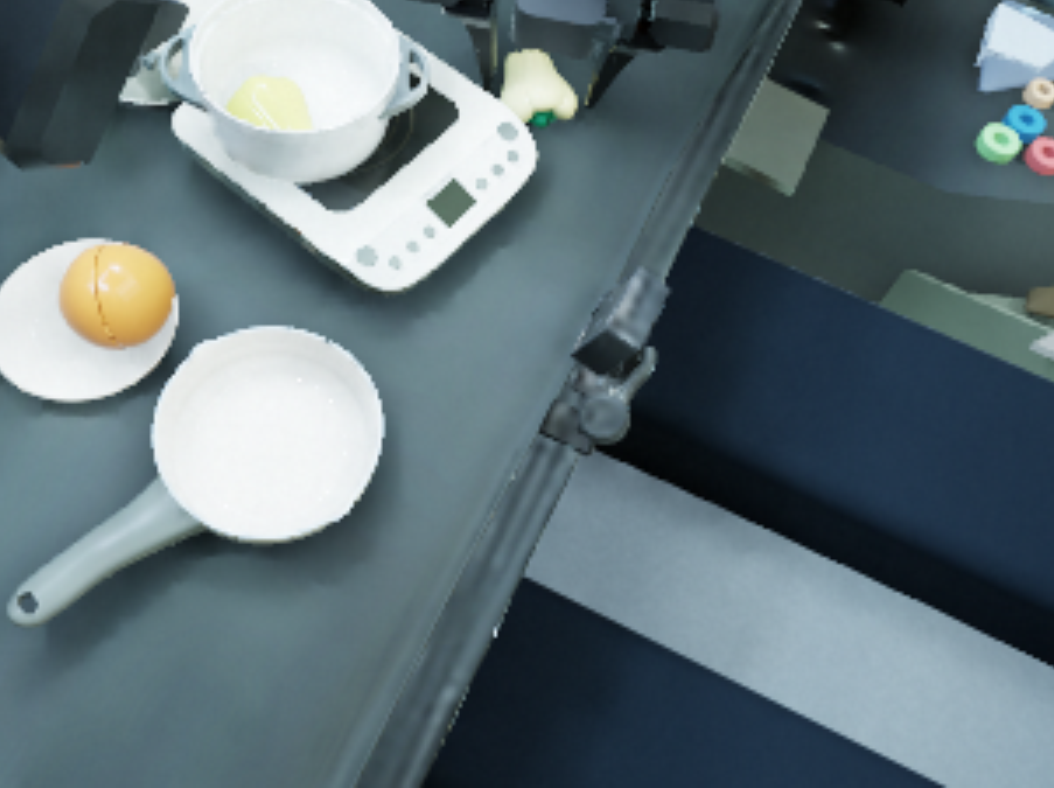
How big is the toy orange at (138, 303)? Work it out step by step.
True size ≈ 5.4 cm
Edges: (118, 241), (150, 339)
Size in the image = √((150 − 118)² + (339 − 241)²) = 103 px
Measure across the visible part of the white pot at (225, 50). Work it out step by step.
True size ≈ 12.2 cm
Edges: (222, 0), (372, 150)
Size in the image = √((372 − 222)² + (150 − 0)²) = 212 px
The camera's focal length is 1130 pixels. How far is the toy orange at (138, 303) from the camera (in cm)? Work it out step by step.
Depth = focal length × true size ÷ size in the image = 1130 × 5.4 ÷ 103 = 59.2 cm
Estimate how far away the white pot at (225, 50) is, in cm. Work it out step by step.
Depth = focal length × true size ÷ size in the image = 1130 × 12.2 ÷ 212 = 65.0 cm
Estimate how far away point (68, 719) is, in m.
0.525
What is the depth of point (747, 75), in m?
0.784
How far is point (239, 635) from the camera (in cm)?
55.3
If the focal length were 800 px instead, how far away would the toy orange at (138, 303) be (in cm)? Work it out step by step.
Depth = focal length × true size ÷ size in the image = 800 × 5.4 ÷ 103 = 41.9 cm
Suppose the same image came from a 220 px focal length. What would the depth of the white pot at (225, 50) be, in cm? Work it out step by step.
Depth = focal length × true size ÷ size in the image = 220 × 12.2 ÷ 212 = 12.7 cm
